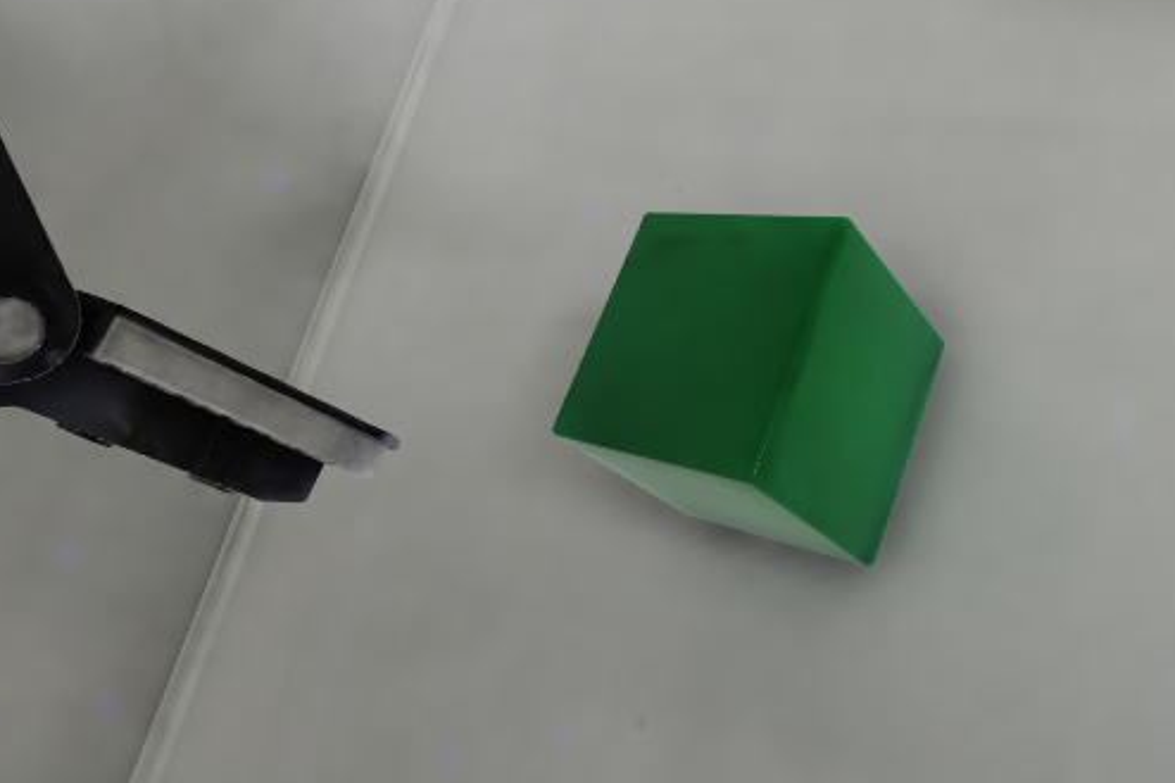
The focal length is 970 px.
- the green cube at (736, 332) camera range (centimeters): 17.2
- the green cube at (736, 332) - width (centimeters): 6.8
